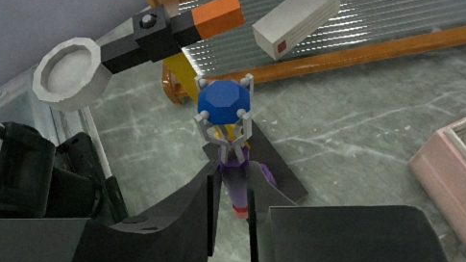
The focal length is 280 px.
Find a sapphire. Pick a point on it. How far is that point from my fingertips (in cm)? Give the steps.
Where the fingertips would meet: pixel (235, 157), depth ≈ 14.3 cm
Sapphire: pixel (211, 98), depth ≈ 9.1 cm
Forward = object depth - fingertip depth = 9.1 - 14.3 = -5.2 cm
Right of the fingertips ≈ -0.6 cm
Down from the fingertips ≈ -2.1 cm
Total distance = sqrt(forward^2 + right^2 + down^2) = sqrt((-5.2)^2 + (-0.6)^2 + (-2.1)^2) = 5.6 cm
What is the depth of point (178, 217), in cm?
7.8
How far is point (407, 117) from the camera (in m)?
0.30
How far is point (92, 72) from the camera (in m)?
0.17
